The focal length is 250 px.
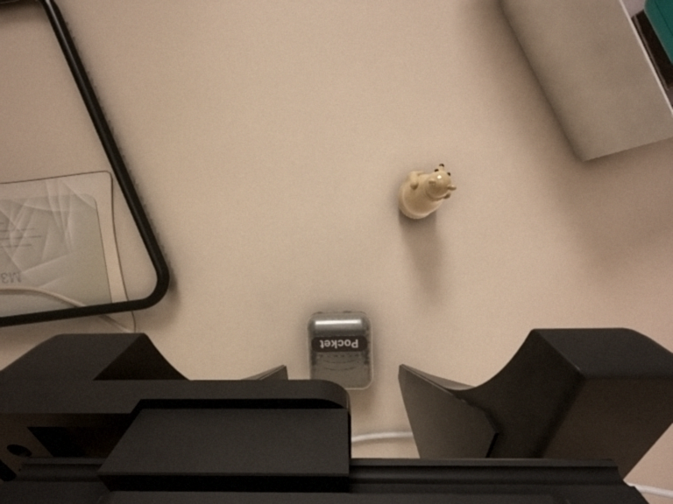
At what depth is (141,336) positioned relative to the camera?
0.161 feet

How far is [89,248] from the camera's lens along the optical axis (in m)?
0.17

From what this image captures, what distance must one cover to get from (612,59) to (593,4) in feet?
0.08

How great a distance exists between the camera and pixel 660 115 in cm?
11.2

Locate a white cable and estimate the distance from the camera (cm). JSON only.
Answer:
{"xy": [372, 436], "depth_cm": 17.4}

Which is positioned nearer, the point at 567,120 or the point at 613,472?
the point at 613,472

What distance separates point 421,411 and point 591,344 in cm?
8.6

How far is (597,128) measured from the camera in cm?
13.7

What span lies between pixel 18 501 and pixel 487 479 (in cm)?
5.9

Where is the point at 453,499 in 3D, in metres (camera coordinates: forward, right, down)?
(0.025, 0.012, 0.025)

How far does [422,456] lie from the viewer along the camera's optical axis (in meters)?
0.11

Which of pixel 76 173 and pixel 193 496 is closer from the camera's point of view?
pixel 193 496

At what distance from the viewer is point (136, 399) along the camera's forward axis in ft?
0.12

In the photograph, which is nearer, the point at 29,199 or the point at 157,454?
the point at 157,454

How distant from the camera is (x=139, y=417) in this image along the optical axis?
0.114ft

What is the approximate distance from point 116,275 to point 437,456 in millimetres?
209

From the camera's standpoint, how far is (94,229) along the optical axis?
16.7 cm

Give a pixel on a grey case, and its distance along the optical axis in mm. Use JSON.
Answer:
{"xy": [329, 353], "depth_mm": 151}

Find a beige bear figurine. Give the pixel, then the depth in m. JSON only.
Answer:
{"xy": [424, 187], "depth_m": 0.125}

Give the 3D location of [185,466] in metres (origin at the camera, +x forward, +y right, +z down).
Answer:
(0.029, -0.017, 0.025)
